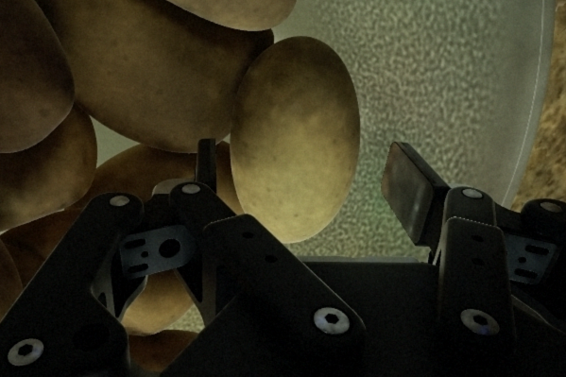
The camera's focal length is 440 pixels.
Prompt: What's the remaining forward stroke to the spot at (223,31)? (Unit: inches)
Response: Around 0.3 in

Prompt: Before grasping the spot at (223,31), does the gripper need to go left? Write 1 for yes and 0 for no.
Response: 1

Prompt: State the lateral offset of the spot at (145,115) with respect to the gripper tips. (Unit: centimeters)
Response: 5.9 cm to the left

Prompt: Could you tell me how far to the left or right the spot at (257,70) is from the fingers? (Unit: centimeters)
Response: 1.6 cm to the left

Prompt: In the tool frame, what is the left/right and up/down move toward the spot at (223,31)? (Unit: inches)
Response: 1.1 in to the left / 1.8 in up

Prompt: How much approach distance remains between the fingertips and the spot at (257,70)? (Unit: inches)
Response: Around 0.3 in

